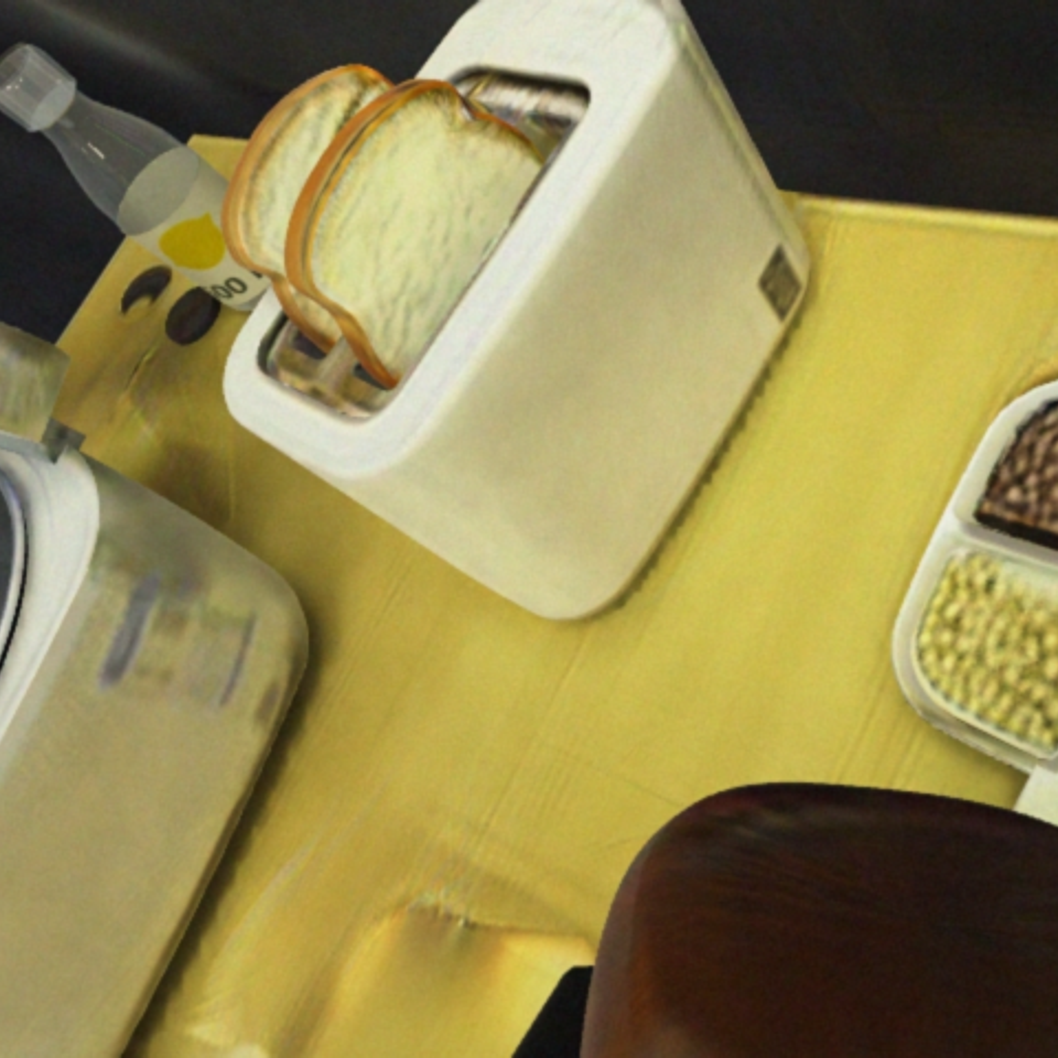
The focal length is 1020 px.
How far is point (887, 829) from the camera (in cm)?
5.1
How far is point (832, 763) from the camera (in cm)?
39.7
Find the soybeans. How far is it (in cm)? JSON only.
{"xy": [992, 627], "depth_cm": 37.4}
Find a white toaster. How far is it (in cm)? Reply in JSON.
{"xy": [702, 270], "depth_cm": 41.3}
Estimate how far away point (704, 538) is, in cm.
46.4
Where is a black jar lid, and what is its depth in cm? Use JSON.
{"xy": [190, 320], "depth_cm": 70.8}
